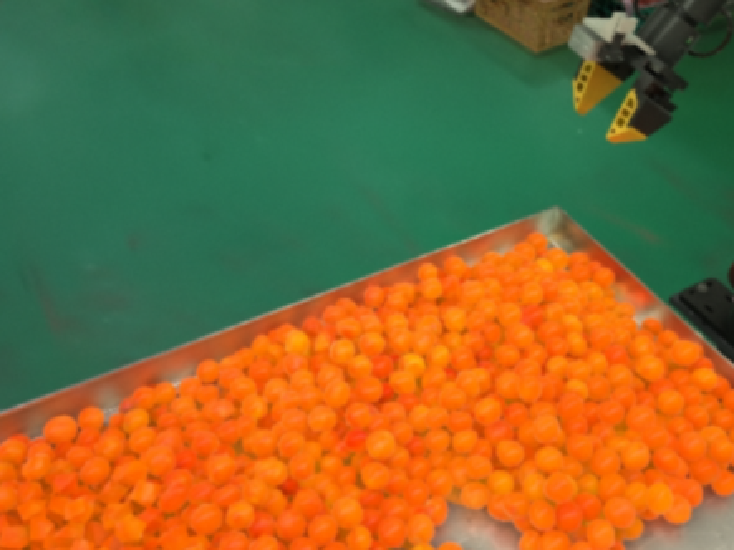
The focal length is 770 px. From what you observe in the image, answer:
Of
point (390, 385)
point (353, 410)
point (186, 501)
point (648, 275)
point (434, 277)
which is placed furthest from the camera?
point (648, 275)

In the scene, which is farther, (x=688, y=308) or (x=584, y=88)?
(x=688, y=308)

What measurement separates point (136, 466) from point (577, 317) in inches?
22.22

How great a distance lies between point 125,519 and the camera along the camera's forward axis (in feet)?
2.425

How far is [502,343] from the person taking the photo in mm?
957

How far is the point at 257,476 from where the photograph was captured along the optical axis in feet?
2.601

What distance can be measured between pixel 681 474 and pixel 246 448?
48.1cm

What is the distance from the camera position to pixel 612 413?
2.761 ft

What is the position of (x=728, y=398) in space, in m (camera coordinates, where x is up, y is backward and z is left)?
(-0.145, -0.872, -0.423)

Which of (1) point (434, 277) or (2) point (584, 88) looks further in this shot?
(1) point (434, 277)

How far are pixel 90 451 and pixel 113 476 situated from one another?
4.3 centimetres

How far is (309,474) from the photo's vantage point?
2.653 feet

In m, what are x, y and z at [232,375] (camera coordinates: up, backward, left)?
(-0.118, -0.912, 0.158)

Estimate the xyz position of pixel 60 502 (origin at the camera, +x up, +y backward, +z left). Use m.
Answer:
(-0.227, -0.778, 0.304)

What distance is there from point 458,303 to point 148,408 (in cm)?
40.7

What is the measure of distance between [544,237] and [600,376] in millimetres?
275

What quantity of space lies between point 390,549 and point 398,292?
32.9cm

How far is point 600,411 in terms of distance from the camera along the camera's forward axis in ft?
2.789

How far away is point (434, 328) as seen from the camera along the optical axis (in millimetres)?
931

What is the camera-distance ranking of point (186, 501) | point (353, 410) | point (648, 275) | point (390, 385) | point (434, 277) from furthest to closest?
1. point (648, 275)
2. point (434, 277)
3. point (390, 385)
4. point (353, 410)
5. point (186, 501)

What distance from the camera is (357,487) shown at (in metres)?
0.820

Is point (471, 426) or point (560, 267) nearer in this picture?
point (471, 426)

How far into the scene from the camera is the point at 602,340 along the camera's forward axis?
0.928m
